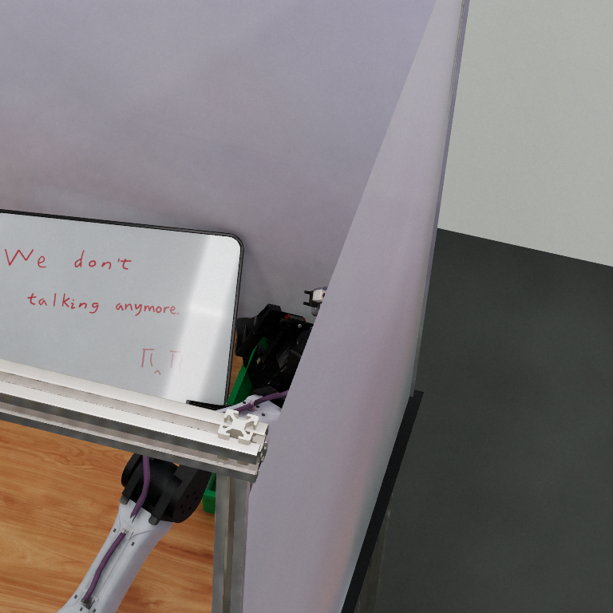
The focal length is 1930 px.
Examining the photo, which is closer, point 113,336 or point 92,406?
point 92,406

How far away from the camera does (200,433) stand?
5.621ft

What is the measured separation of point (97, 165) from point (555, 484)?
1.378m

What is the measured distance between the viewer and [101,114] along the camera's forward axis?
2.936 m

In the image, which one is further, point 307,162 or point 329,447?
point 307,162

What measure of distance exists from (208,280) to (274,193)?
0.591ft

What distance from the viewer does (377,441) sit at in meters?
2.816

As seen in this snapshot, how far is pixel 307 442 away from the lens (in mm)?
2061

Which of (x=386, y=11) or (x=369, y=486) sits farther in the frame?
(x=369, y=486)

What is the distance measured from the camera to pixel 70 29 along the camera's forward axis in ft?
9.302

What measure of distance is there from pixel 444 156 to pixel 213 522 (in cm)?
64.2

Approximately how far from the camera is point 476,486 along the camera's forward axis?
3.929m

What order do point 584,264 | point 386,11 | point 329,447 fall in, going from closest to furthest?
point 329,447 < point 386,11 < point 584,264

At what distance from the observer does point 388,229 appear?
7.677ft

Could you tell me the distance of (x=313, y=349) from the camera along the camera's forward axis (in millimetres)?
1939

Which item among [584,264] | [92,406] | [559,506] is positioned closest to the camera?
[92,406]

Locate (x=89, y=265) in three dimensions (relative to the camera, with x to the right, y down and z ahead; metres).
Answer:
(-0.338, -0.064, 3.014)

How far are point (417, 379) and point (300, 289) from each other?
3.564 ft

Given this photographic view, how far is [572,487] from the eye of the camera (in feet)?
12.927

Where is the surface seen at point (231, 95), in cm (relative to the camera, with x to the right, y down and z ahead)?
(-11.1, -31.0, 283.9)

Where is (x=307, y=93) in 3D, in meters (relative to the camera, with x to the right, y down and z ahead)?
(0.002, -0.308, 2.797)

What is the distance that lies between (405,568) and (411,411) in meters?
0.699

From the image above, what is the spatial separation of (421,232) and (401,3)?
0.327 m
